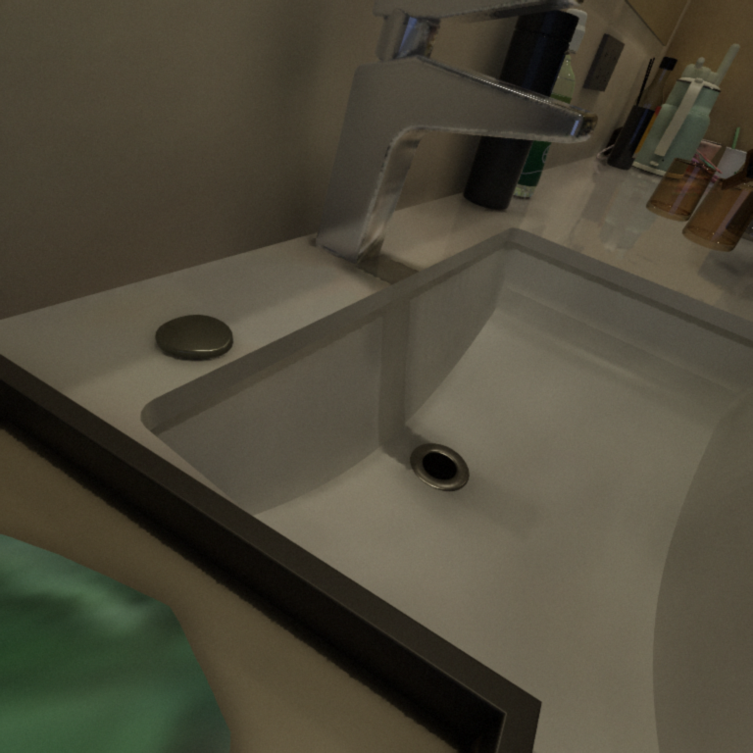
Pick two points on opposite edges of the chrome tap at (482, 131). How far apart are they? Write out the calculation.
True size ≈ 17.6 cm
Edges: (340, 131), (593, 131)
Apparent size = 593 − 340 = 253 px
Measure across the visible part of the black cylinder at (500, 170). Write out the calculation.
True size ≈ 6.5 cm
Edges: (472, 161), (519, 177)
Apparent size = √((519 − 472)² + (177 − 161)²) = 50 px
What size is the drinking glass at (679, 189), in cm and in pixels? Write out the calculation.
True size ≈ 11.6 cm
Edges: (664, 217), (695, 161)
Apparent size = √((695 − 664)² + (217 − 161)²) = 64 px
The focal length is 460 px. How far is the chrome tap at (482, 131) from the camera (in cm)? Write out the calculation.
Depth = focal length × true size / apparent size = 460 × 17.6 / 253 = 32.0 cm
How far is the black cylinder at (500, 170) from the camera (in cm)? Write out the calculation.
Depth = focal length × true size / apparent size = 460 × 6.5 / 50 = 59.8 cm
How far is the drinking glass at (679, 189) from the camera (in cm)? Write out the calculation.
Depth = focal length × true size / apparent size = 460 × 11.6 / 64 = 83.4 cm
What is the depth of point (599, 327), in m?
0.57
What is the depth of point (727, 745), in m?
0.25
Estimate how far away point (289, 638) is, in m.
0.15
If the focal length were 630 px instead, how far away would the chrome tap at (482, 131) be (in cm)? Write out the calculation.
Depth = focal length × true size / apparent size = 630 × 17.6 / 253 = 43.8 cm
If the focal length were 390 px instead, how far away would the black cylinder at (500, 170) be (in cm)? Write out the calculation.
Depth = focal length × true size / apparent size = 390 × 6.5 / 50 = 50.7 cm
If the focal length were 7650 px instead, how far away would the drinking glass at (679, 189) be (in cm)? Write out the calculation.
Depth = focal length × true size / apparent size = 7650 × 11.6 / 64 = 1386.6 cm
